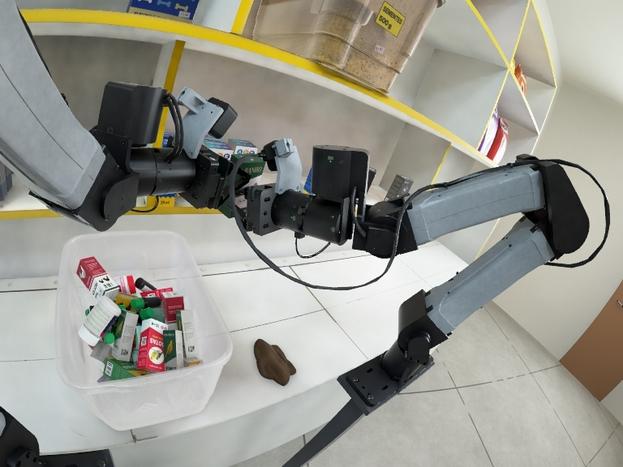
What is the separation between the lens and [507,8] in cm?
60.4

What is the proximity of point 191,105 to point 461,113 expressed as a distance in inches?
34.94

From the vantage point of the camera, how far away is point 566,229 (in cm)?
25.4

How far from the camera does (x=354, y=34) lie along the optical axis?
0.347 metres

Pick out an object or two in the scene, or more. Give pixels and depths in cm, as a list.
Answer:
- red box (150,352): 40.9 cm
- green white box (187,338): 47.3 cm
- white bottle (102,314): 37.5 cm

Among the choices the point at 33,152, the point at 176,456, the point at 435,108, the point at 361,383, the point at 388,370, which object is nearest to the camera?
the point at 33,152

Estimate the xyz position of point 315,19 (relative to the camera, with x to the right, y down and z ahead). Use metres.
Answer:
(0.006, -0.326, 0.351)

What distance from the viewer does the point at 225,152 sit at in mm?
540

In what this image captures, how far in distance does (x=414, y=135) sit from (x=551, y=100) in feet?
3.586

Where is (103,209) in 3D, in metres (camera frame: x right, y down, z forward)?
(-0.168, -0.019, 0.188)

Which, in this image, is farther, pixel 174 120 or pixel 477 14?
pixel 477 14

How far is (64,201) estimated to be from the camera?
14.6cm

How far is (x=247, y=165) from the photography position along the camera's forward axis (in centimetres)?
41.9

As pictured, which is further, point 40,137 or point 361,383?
point 361,383

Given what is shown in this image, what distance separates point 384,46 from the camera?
1.273ft

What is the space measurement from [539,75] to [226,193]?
1.795 meters

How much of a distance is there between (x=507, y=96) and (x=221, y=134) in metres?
1.252

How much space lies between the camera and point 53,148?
121 mm
